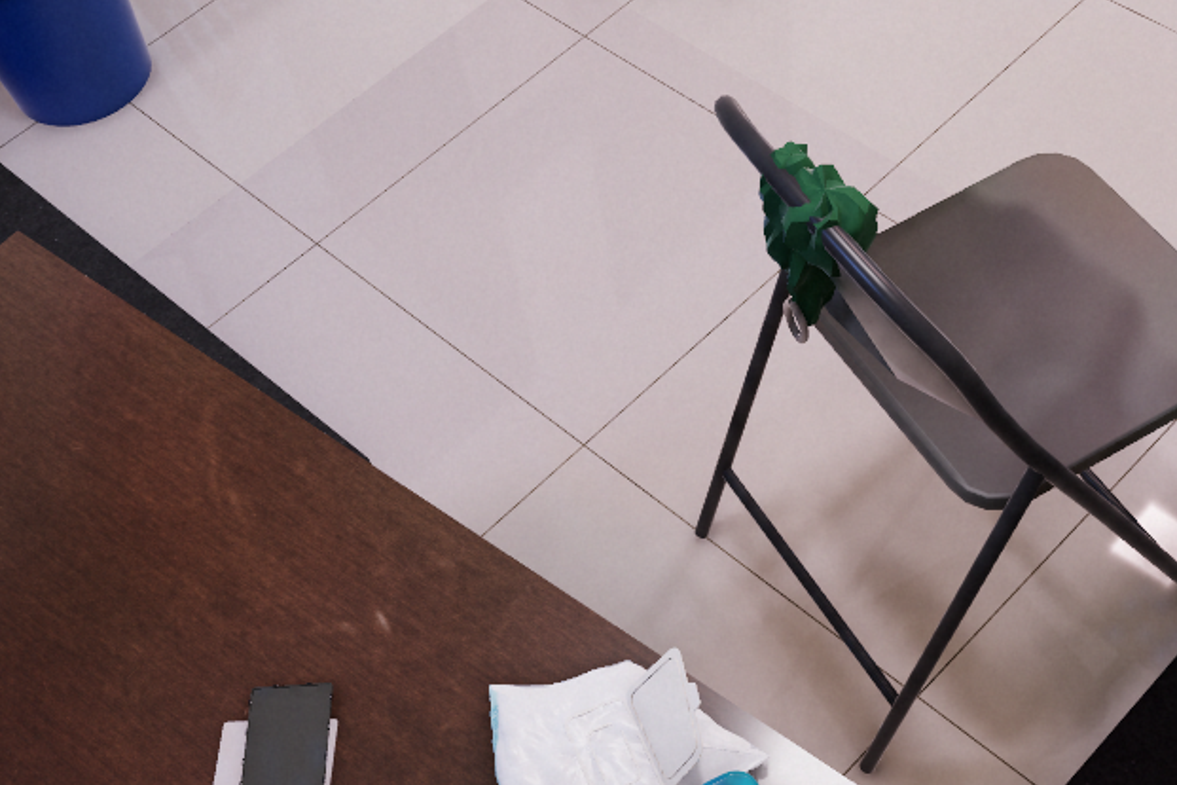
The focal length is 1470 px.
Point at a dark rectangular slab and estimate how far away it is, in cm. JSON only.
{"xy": [281, 746], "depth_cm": 107.3}
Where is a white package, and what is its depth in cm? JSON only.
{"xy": [611, 746], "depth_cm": 102.2}
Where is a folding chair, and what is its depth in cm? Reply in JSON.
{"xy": [971, 340], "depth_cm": 157.0}
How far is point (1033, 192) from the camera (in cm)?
165.9
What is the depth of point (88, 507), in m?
1.199
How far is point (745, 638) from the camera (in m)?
1.925
